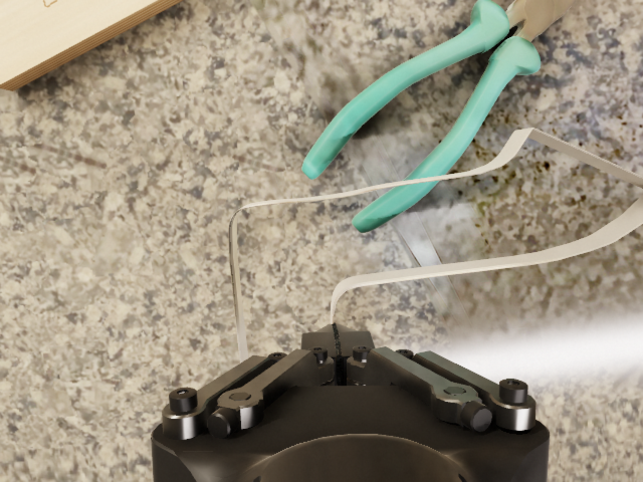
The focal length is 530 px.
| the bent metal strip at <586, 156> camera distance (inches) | 8.9 |
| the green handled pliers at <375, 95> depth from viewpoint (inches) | 10.3 |
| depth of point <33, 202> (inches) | 11.2 |
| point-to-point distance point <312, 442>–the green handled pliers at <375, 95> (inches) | 7.8 |
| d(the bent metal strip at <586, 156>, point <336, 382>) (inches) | 5.7 |
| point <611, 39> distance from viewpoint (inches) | 10.9 |
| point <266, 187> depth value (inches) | 11.2 |
